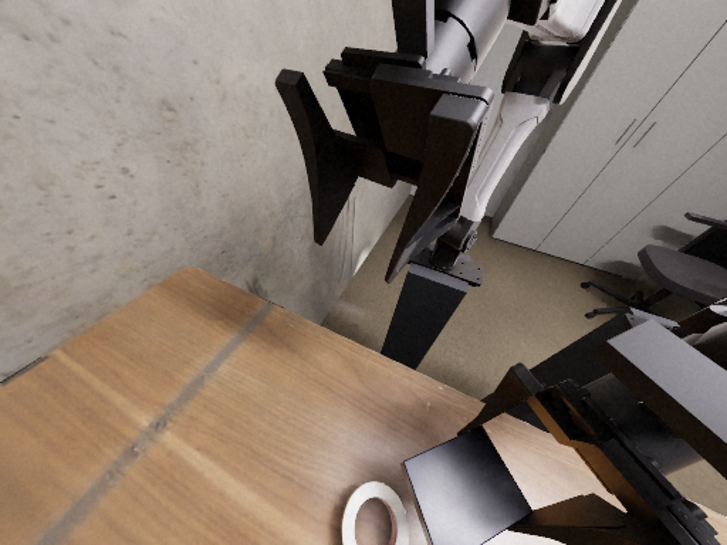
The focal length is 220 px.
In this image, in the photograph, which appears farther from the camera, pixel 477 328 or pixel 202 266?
pixel 477 328

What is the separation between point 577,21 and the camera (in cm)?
25.4

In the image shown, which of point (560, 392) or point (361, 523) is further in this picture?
point (361, 523)

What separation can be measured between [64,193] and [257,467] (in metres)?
0.433

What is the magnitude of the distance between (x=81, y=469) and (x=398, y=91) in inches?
18.75

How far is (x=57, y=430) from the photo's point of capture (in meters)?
0.268

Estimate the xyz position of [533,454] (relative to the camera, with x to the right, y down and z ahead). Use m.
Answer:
(0.227, 0.244, 0.294)

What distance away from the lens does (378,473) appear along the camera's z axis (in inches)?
10.52

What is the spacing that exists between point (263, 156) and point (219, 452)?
59.8 centimetres

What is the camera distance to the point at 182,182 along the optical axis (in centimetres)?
41.4

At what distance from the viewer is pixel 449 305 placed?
0.542 m

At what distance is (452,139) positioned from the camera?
10.0 centimetres

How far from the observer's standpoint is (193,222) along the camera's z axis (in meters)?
0.457

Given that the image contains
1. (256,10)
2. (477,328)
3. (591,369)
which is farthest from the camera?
(477,328)

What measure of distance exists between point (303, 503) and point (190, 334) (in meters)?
0.296

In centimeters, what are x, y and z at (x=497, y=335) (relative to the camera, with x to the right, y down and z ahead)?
(88.0, 41.5, 144.2)

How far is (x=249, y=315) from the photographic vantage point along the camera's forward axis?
1.318ft
